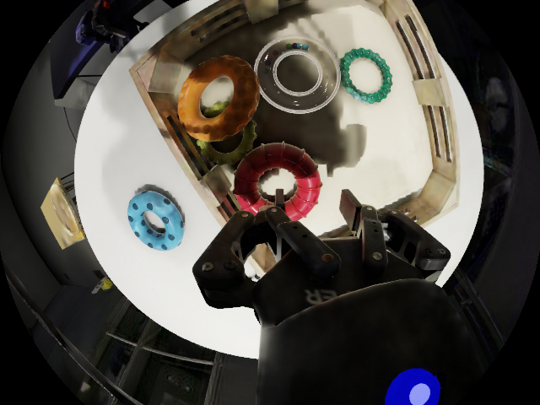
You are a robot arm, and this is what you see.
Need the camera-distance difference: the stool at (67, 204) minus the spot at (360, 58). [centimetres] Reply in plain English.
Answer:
Taking the spot at (360, 58) as the reference, the stool at (67, 204) is farther away by 53.0cm.
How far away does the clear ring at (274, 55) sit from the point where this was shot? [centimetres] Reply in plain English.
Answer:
The depth at the clear ring at (274, 55) is 13.6cm.
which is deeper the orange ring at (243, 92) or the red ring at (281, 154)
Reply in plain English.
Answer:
Seen from the camera, of the orange ring at (243, 92) and the red ring at (281, 154) the further one is the red ring.
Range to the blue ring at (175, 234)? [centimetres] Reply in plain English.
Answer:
The distance between the lens and the blue ring at (175, 234) is 22.9cm.
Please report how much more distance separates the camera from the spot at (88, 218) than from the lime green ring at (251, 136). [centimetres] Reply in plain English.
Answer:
How much farther the spot at (88, 218) is than the lime green ring at (251, 136) from the camera: 9.6cm.
